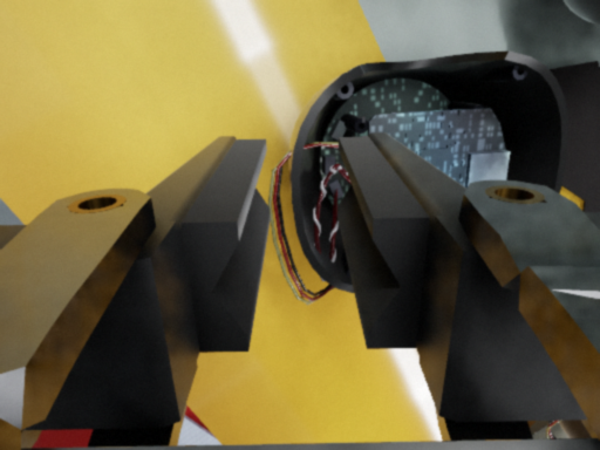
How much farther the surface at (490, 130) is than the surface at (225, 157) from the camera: 52 mm.
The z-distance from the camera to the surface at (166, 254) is 50 mm.
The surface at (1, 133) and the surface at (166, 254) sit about 117 mm from each other.
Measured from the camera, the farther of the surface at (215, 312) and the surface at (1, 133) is the surface at (1, 133).
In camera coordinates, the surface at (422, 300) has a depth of 60 mm.
